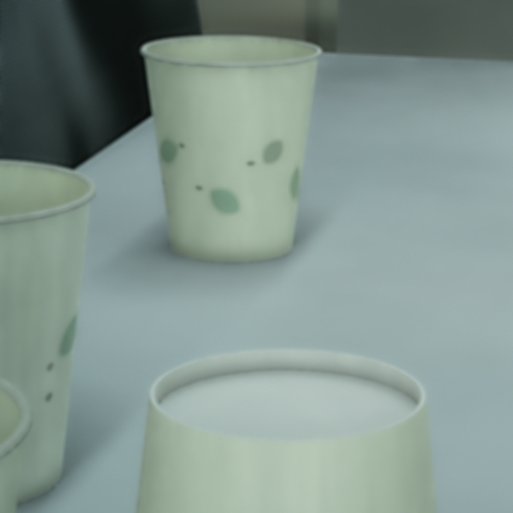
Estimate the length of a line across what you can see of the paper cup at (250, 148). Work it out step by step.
Physical span ~ 6.0 cm
Endpoints: (157, 148), (305, 148)
Span in the image = 305 - 157 = 148 px
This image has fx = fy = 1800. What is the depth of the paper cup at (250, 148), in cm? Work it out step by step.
Depth = focal length * physical span / span in the image = 1800 * 6.0 / 148 = 73.0 cm
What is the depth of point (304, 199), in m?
0.848
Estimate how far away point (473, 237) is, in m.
0.786
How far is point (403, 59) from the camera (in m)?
1.264
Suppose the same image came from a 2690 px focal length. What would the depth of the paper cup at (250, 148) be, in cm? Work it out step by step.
Depth = focal length * physical span / span in the image = 2690 * 6.0 / 148 = 109.1 cm
